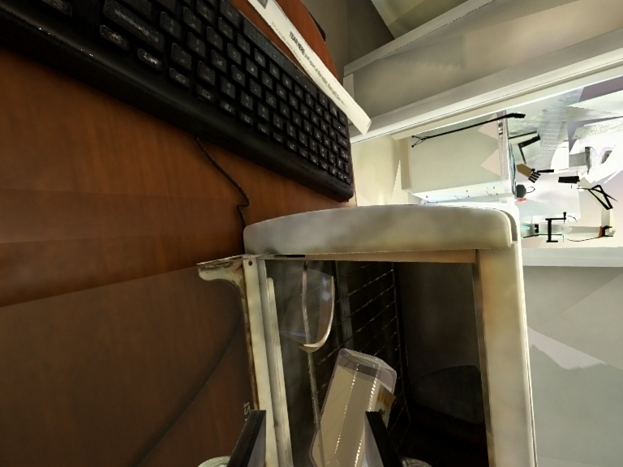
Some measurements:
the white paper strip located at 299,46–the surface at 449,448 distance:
52.3cm
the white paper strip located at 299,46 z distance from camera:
32.1cm
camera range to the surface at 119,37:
15.5cm
